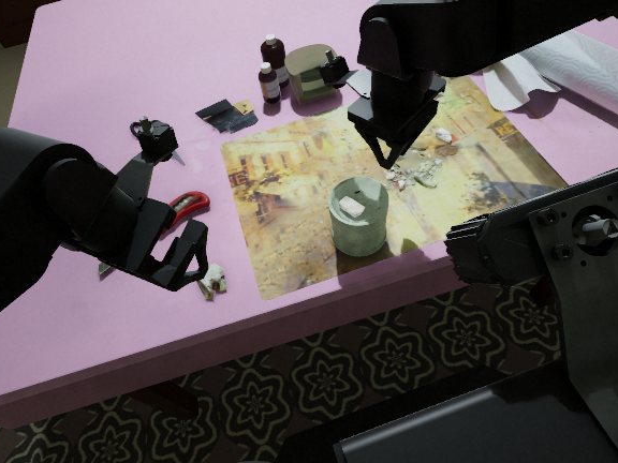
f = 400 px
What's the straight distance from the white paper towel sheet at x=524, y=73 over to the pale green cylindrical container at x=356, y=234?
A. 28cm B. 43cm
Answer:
B.
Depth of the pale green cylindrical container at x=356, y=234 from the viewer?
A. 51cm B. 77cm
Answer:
A.
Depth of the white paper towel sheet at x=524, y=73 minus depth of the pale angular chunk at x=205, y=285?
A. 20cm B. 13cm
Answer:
B.
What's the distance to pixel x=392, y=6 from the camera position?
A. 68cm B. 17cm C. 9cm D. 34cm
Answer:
D.
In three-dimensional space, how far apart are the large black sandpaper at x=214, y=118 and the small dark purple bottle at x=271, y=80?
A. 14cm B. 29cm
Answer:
A.
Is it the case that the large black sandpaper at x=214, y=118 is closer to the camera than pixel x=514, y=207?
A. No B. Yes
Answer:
A.
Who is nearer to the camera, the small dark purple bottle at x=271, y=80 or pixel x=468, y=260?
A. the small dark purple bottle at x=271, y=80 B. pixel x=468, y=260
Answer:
B.
